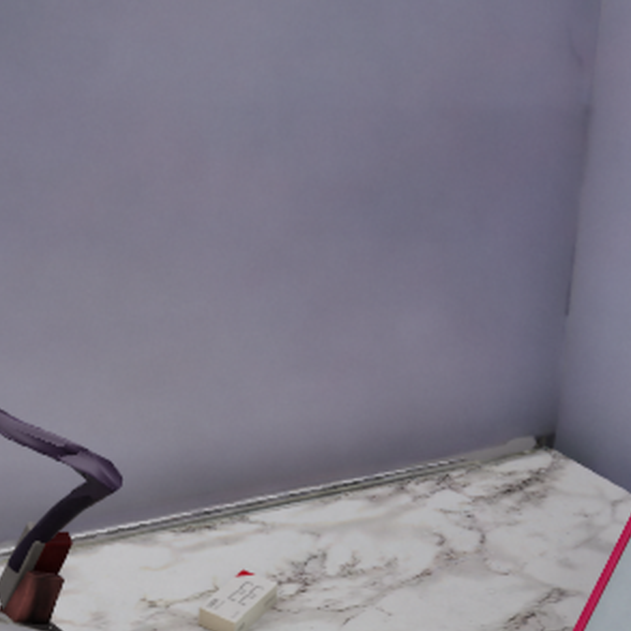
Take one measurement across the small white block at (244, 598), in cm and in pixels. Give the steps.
Actual size ≈ 5.4 cm
Opposite edges: (209, 630), (266, 579)
Apparent size = √((266 − 209)² + (630 − 579)²) = 76 px
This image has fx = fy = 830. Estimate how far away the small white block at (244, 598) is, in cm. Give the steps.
Distance from the camera = focal length × actual size / apparent size = 830 × 5.4 / 76 = 59.0 cm
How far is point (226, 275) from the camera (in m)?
0.703
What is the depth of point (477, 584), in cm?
62.2
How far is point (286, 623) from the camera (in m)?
0.570
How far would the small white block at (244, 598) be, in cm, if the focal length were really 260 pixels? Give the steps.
Distance from the camera = focal length × actual size / apparent size = 260 × 5.4 / 76 = 18.5 cm
